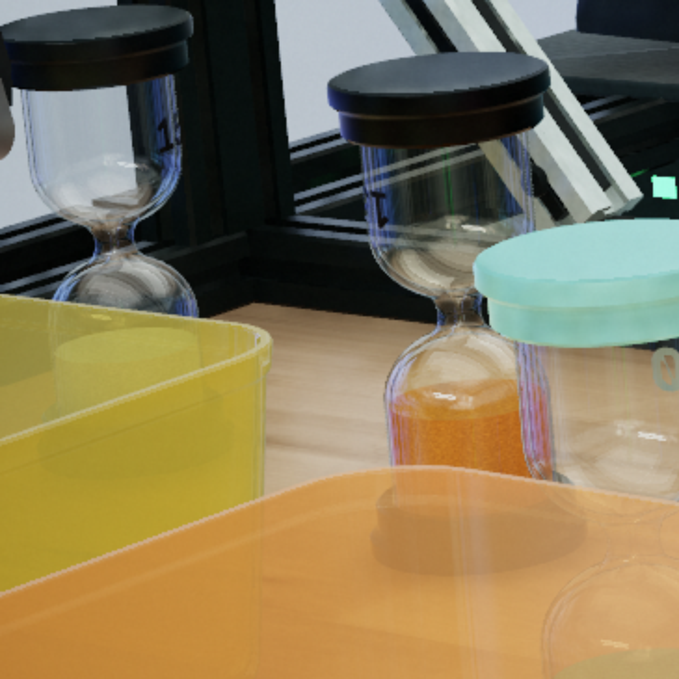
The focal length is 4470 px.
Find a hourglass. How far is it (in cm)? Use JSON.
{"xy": [86, 123], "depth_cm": 100.1}
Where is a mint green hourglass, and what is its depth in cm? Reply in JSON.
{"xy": [577, 292], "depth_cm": 72.5}
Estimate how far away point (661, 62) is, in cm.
133.5
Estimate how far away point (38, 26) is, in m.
1.01
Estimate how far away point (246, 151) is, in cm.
116.8
